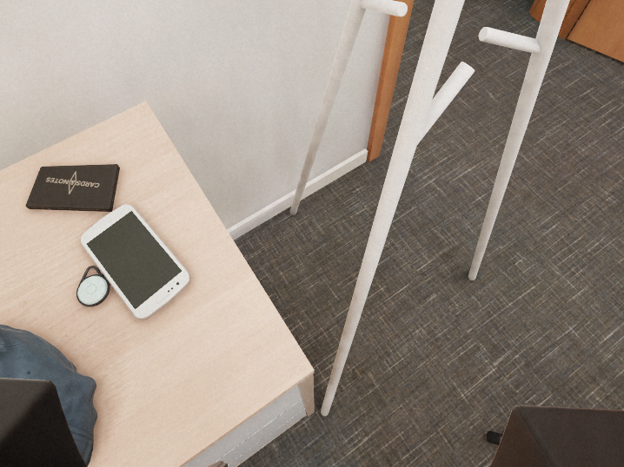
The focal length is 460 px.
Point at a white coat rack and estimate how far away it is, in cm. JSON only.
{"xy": [439, 32], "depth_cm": 30.7}
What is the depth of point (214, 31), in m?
0.683
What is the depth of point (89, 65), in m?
0.607
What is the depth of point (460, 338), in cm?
108.7
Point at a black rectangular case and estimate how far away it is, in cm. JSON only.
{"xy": [48, 189], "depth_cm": 53.6}
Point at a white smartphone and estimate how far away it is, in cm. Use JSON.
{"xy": [148, 269], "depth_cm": 48.2}
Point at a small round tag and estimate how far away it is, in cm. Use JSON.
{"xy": [99, 291], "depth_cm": 47.4}
